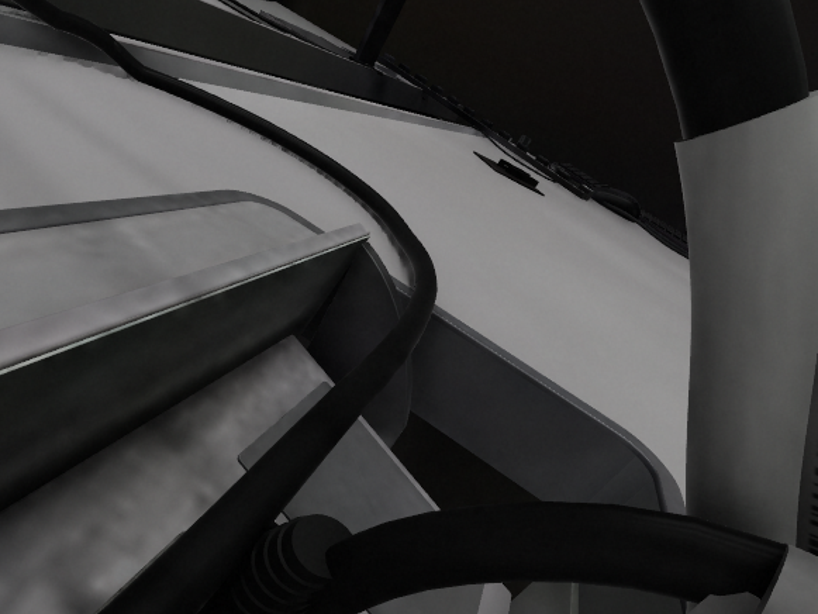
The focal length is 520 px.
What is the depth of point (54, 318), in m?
0.065
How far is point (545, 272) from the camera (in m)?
0.291
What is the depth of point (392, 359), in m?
0.107
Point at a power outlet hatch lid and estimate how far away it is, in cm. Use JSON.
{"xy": [54, 341], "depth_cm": 6.3}
